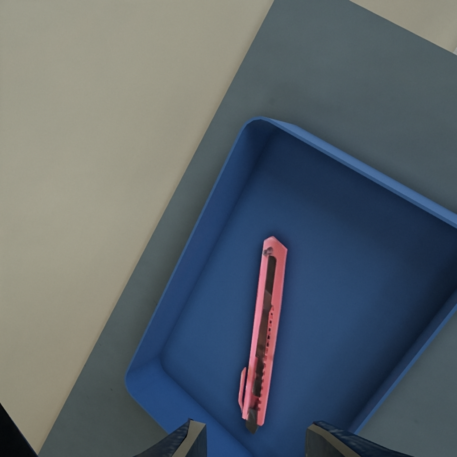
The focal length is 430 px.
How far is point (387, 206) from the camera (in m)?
0.225
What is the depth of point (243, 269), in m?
0.273
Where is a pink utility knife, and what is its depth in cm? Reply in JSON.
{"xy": [274, 291], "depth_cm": 25.5}
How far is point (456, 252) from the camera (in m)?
0.212
